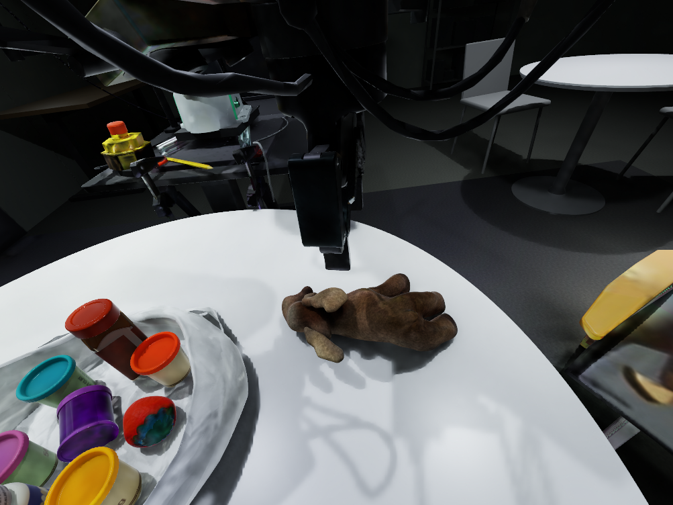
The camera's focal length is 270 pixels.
Query: Give me the depth of pixel (137, 501). (in meters)
Result: 0.252 m.
Query: Give me the depth of the red strawberry at (149, 424). (in meters)
Result: 0.267 m.
Query: Give me the depth of the brown plush animal at (362, 315). (in meters)
Result: 0.310 m.
Query: Give me the depth of the purple cylinder at (95, 411). (in meters)
Result: 0.282 m.
Query: Give me the depth of pixel (364, 7). (in meters)
Result: 0.132 m.
Query: Give me the depth of pixel (296, 14). (in meters)
Result: 0.105 m.
